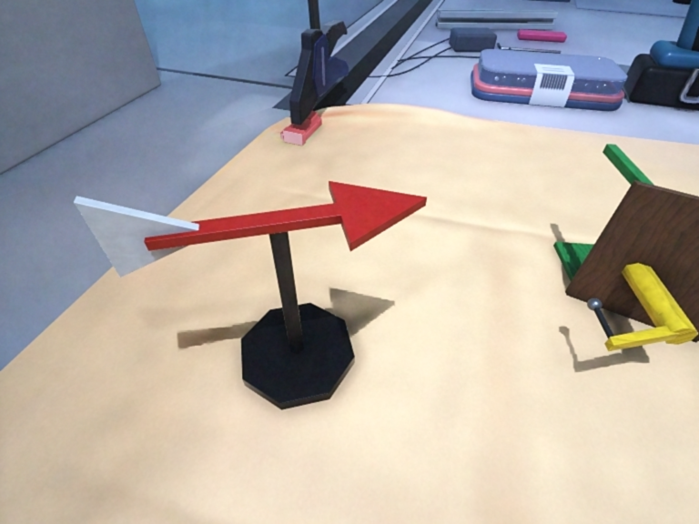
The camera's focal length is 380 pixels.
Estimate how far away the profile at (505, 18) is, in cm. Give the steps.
Actual span ≈ 23.6 cm
Edge pixels: (436, 18), (553, 19)
Apparent span = √((553 - 436)² + (19 - 18)²) = 117 px
Distance from the camera = focal length · actual span / apparent span = 380 · 23.6 / 117 = 76.6 cm
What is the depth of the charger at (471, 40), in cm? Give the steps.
Actual span ≈ 7.9 cm
Edge pixels: (448, 40), (496, 40)
Apparent span = 496 - 448 = 48 px
Distance from the camera = focal length · actual span / apparent span = 380 · 7.9 / 48 = 62.5 cm
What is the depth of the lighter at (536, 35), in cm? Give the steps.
Actual span ≈ 8.8 cm
Edge pixels: (517, 34), (566, 37)
Apparent span = √((566 - 517)² + (37 - 34)²) = 49 px
Distance from the camera = focal length · actual span / apparent span = 380 · 8.8 / 49 = 68.2 cm
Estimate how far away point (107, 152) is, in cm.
39.7
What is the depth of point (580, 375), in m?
0.219
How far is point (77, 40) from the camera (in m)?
0.404
